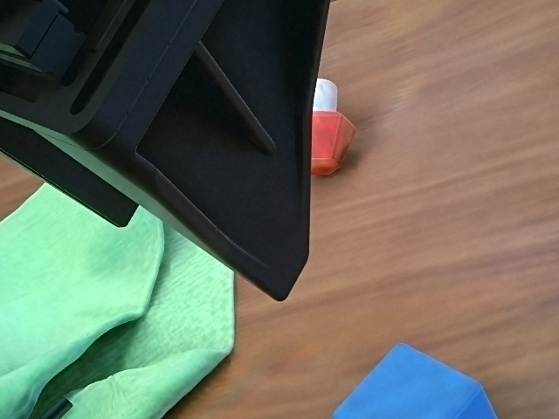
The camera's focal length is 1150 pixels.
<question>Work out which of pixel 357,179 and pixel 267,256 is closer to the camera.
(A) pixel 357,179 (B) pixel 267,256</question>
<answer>(B)</answer>
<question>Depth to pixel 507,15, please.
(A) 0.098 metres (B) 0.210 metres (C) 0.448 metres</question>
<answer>(C)</answer>
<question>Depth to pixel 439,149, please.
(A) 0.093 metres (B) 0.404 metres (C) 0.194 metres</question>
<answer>(B)</answer>
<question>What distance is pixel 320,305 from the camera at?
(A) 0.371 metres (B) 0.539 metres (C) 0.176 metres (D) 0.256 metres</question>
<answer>(A)</answer>
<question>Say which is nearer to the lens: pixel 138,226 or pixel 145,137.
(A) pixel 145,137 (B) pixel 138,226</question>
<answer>(A)</answer>
